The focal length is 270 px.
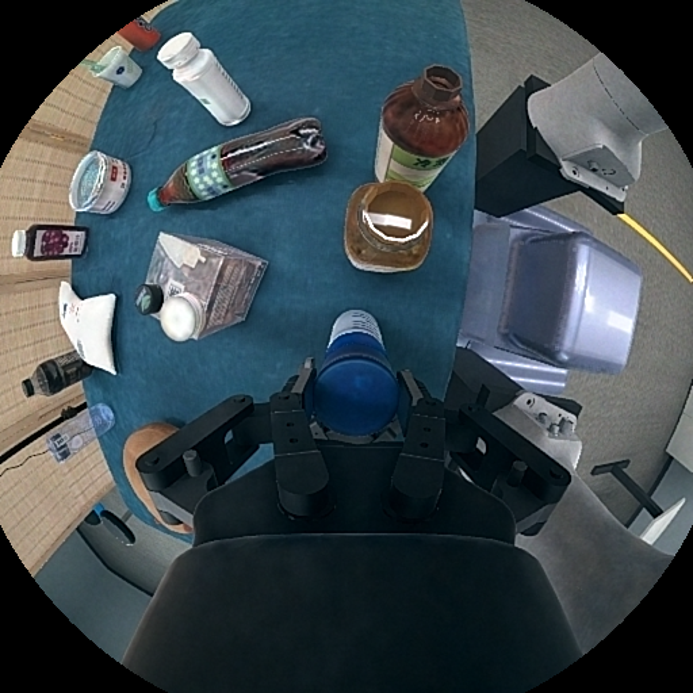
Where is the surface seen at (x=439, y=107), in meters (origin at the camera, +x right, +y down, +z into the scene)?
(0.056, -0.144, 0.109)

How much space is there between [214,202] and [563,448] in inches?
21.38

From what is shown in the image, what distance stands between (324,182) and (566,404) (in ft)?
1.527

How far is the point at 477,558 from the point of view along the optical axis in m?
0.021

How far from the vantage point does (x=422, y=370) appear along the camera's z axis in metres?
0.334

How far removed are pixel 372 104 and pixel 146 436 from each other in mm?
544

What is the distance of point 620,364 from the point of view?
284 mm

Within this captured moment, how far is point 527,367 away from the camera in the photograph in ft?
2.245

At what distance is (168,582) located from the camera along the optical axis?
2.0cm

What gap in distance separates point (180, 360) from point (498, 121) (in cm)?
66.7

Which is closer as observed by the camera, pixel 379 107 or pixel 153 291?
pixel 153 291

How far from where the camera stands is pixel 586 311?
10.60 inches

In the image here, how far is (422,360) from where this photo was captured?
33.0cm

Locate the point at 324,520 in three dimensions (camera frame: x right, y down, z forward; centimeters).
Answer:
(-0.5, 4.0, 5.2)

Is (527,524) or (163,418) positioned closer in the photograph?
(527,524)

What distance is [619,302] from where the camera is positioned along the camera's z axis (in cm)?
25.9

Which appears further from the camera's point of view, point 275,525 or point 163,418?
point 163,418
